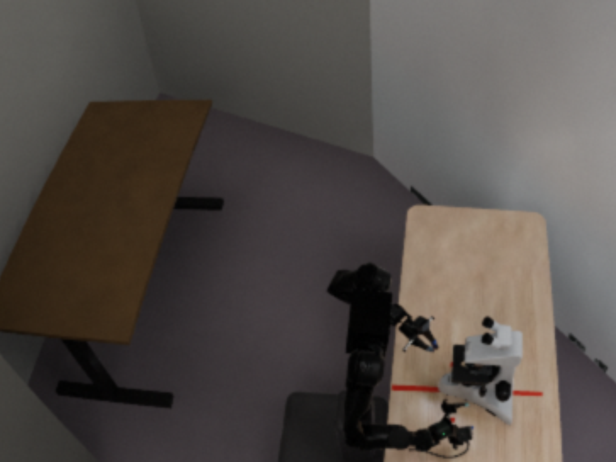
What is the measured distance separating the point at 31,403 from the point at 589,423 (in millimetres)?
2435

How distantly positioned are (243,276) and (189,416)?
868mm

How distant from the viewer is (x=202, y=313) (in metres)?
3.50

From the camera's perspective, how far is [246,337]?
337.5 centimetres

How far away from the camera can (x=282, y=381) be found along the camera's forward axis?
3185mm

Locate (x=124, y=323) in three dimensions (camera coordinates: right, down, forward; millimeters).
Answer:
(-748, 368, 2608)

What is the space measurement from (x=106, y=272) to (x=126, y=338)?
370mm

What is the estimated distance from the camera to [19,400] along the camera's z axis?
2.25 m

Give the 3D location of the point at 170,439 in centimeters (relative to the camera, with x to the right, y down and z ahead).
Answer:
(-68.1, 98.1, 303.7)

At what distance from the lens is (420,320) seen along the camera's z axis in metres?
2.14

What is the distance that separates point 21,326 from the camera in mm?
2646

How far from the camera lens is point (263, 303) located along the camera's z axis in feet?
11.49

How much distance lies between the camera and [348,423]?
6.118ft

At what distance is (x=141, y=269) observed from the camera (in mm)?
2784

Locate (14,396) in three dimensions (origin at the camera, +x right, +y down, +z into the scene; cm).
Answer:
(-108.6, 58.8, 221.9)

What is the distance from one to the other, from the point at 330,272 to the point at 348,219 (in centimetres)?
39.1
